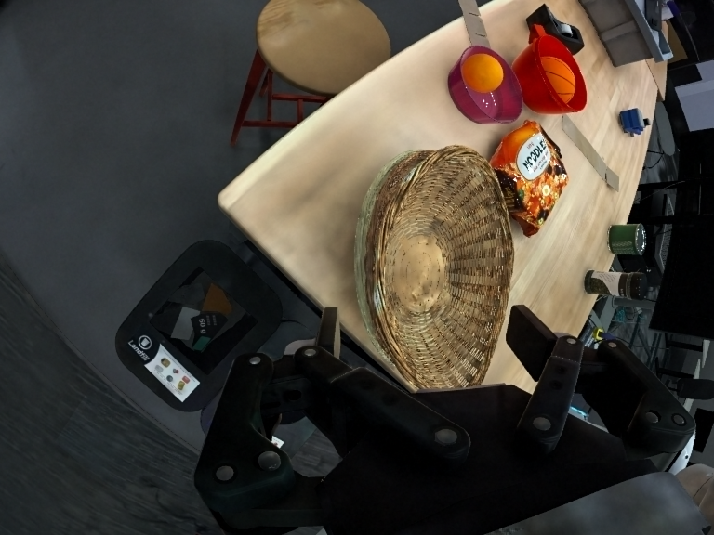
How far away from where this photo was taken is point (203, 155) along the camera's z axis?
117.5cm

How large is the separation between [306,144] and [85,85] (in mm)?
1408

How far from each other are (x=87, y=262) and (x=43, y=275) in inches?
9.27

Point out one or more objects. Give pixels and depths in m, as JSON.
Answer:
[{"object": "green can", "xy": [631, 237], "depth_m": 0.522}, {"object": "black waste bin", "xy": [241, 312], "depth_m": 1.057}, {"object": "orange packet", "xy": [545, 173], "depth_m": 0.414}, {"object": "grey plastic bin", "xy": [620, 41], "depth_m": 0.560}, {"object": "brown basket", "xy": [416, 286], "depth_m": 0.338}]

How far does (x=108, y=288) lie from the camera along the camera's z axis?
105.0 centimetres

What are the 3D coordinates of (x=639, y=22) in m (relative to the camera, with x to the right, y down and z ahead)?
(0.730, -0.634, 0.468)

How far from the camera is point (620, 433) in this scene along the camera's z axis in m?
0.082

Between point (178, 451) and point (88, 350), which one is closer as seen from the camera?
point (88, 350)

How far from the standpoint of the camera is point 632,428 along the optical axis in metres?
0.066

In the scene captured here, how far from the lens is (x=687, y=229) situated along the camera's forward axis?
112.3cm

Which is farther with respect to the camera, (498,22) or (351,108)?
(498,22)

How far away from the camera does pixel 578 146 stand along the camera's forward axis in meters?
0.527

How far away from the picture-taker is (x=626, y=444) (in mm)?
65

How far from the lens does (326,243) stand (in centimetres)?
35.0

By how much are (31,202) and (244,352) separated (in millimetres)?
1174

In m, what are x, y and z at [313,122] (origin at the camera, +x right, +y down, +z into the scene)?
(-0.047, -0.158, 0.337)

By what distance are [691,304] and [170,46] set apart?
2566 mm

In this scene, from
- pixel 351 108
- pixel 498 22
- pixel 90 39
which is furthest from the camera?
pixel 90 39
